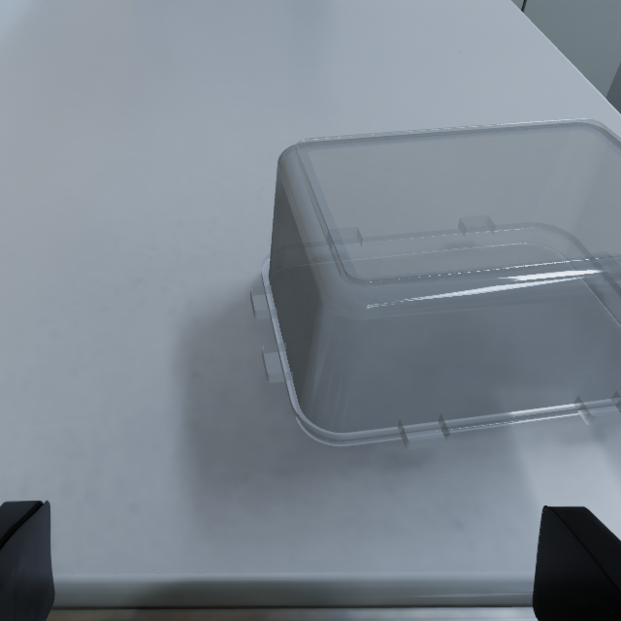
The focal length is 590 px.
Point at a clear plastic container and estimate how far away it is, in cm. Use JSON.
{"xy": [451, 282], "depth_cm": 19.8}
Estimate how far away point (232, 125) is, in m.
0.446
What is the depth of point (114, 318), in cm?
29.7
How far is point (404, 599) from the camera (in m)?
0.203
